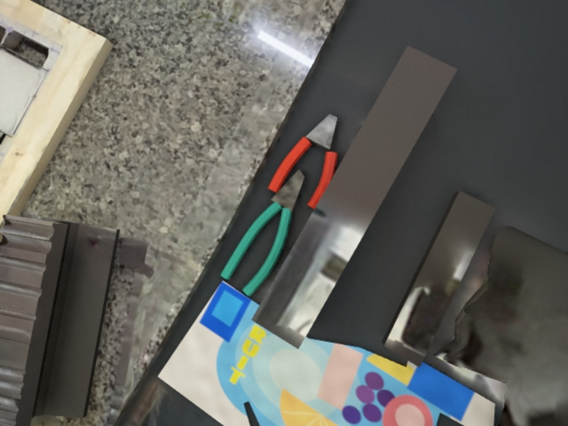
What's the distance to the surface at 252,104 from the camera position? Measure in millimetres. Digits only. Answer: 515
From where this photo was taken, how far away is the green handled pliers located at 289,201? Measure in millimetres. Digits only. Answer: 509
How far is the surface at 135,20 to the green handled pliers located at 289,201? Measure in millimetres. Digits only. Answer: 323
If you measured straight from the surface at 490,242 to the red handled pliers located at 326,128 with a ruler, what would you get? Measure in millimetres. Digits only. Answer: 244
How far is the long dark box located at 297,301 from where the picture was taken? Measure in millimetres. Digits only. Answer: 402
